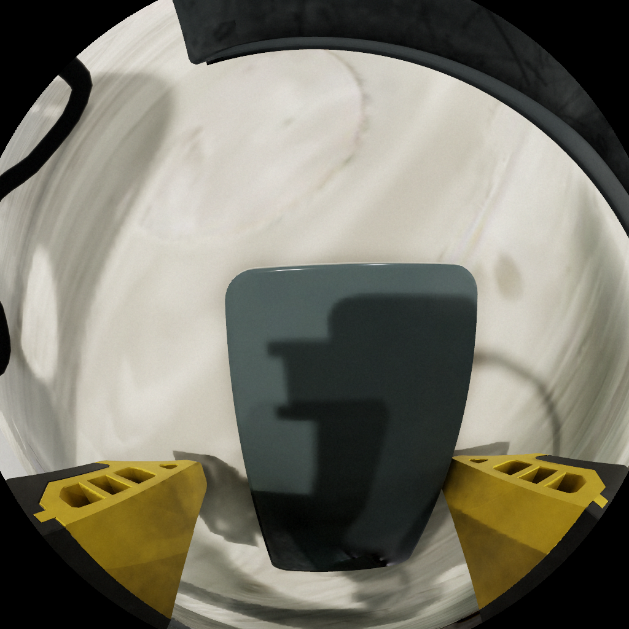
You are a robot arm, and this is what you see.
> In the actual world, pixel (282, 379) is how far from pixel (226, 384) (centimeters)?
2.6 centimetres
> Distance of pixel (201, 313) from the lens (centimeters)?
7.5 centimetres
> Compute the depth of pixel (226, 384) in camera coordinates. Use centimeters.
7.7 centimetres
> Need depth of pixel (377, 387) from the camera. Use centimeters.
6.3 centimetres
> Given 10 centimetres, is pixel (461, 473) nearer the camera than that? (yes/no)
yes
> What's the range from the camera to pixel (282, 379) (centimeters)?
6.4 centimetres
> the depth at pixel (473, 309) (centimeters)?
6.0 centimetres
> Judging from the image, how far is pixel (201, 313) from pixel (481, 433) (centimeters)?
12.0 centimetres
